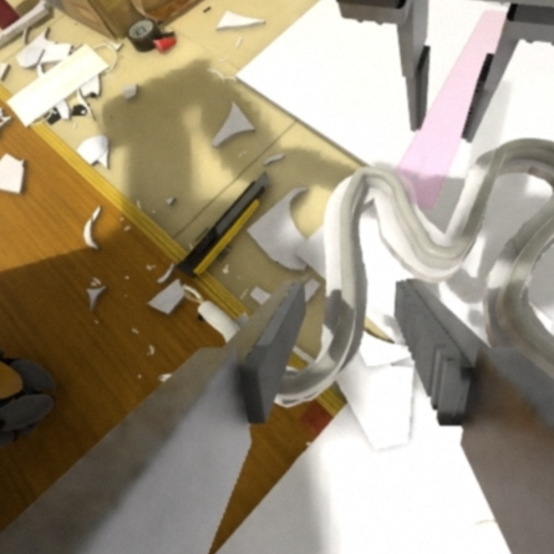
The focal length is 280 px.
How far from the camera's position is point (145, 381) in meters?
0.36

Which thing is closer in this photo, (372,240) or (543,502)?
(543,502)

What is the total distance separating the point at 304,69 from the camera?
488 millimetres

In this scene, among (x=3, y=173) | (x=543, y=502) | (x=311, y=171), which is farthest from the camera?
(x=3, y=173)

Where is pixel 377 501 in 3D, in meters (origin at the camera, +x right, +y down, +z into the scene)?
(0.099, 0.211, 0.218)

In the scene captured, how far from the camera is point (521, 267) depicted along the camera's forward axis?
0.10 m

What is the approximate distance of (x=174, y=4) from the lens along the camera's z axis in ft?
2.18

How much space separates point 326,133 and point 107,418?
1.478 feet

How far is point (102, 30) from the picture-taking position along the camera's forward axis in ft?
2.25

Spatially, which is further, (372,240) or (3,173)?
(3,173)

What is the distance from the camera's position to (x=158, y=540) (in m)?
0.03

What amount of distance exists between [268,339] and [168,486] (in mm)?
31

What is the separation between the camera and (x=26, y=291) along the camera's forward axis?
0.49 metres

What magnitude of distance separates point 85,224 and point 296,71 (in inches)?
15.33

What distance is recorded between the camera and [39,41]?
0.75 m

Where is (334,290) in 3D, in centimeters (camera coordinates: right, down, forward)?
(3.0, 0.8, 12.1)

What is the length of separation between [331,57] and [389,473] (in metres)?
0.57
